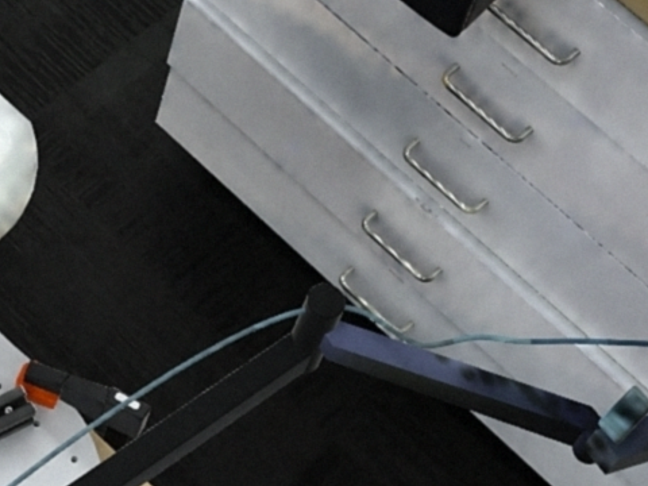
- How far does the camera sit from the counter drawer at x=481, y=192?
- 2.02 m
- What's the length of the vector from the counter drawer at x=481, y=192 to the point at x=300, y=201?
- 0.32 m
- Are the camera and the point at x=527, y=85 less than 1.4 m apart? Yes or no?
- no
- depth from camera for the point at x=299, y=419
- 2.36 m
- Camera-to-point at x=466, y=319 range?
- 2.16 m
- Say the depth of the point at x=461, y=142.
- 1.99 m
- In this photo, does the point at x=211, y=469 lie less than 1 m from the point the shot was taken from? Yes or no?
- no
